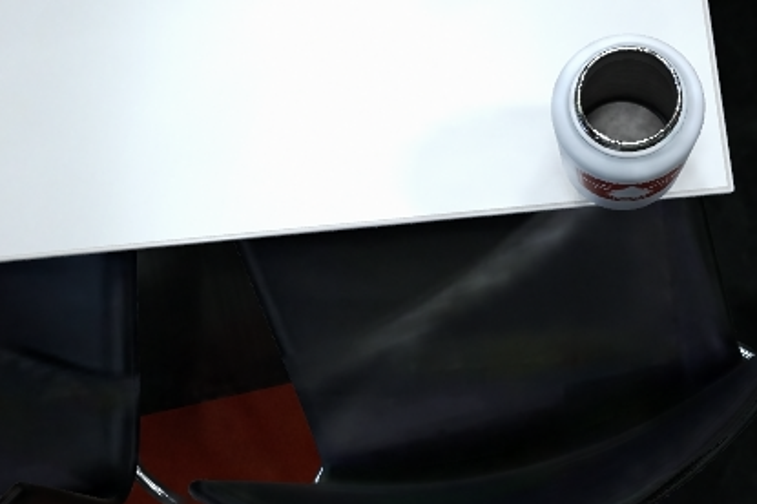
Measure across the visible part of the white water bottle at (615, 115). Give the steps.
Real size ~ 8.8 cm
Endpoints: (554, 85), (690, 153)
Size in pixels = sqrt((690 - 554)**2 + (153 - 85)**2) = 152 px
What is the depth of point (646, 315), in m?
1.146
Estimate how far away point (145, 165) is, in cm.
101.0
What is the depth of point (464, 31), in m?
0.963
